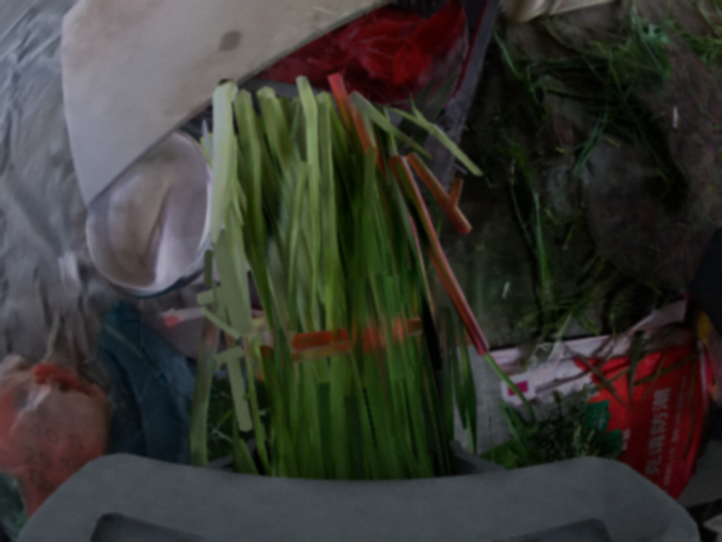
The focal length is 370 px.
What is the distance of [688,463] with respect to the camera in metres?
0.42

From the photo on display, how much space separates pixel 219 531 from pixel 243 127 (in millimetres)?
137

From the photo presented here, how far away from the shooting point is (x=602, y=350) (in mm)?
472

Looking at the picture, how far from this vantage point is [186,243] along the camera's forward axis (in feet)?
1.96

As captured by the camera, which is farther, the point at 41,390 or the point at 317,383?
the point at 41,390

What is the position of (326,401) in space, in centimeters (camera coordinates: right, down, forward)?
(-1.2, 4.6, 12.6)

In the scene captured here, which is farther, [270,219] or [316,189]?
[270,219]

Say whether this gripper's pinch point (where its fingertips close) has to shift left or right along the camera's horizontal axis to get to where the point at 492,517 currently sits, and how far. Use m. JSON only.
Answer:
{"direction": "right", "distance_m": 0.041}

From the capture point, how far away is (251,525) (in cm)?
8.3

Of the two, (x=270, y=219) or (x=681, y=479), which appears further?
(x=681, y=479)

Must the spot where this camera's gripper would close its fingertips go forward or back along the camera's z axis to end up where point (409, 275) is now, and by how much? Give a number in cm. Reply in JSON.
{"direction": "back", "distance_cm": 1.9}

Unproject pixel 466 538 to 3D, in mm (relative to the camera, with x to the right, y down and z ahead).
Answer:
(28, 71, 78)

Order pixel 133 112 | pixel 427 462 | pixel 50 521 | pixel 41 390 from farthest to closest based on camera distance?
pixel 41 390, pixel 133 112, pixel 427 462, pixel 50 521

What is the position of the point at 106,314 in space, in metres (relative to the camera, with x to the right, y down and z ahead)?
(-0.510, 0.086, 0.617)

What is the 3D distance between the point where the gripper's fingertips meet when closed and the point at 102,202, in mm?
475

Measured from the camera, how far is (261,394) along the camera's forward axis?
1.853 ft

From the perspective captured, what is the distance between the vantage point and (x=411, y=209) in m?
0.14

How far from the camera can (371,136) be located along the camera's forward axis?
0.15 m

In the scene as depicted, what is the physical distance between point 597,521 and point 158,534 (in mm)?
124

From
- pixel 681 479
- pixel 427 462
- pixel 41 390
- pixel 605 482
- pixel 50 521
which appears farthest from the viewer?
pixel 41 390

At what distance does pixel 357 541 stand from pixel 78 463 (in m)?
0.81

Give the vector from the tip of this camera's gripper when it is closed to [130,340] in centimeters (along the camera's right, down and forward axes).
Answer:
(-44.3, 4.7, 45.0)

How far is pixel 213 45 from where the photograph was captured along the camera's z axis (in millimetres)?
307

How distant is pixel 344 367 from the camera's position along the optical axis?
125 mm

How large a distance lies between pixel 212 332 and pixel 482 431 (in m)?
0.48

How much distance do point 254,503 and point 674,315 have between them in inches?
25.28
